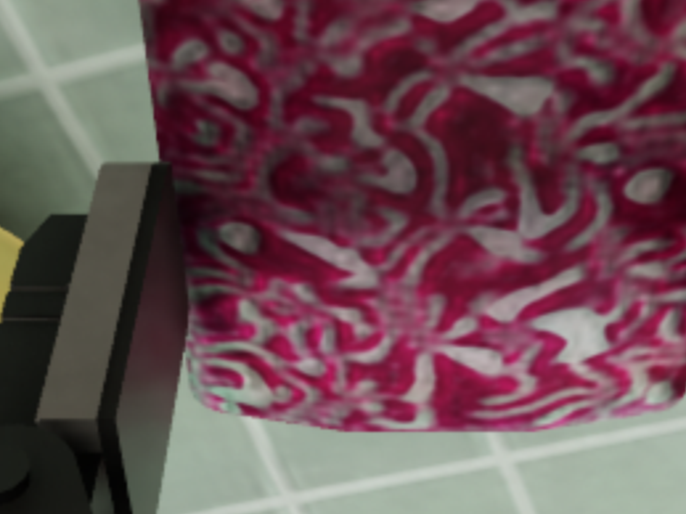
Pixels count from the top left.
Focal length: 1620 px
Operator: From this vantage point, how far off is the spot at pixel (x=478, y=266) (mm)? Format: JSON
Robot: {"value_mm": 166}
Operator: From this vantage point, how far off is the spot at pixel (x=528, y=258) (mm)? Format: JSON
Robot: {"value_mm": 165}
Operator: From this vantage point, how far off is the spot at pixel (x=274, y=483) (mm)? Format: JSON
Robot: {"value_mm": 279}
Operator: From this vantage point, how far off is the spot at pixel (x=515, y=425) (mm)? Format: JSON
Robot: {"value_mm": 181}
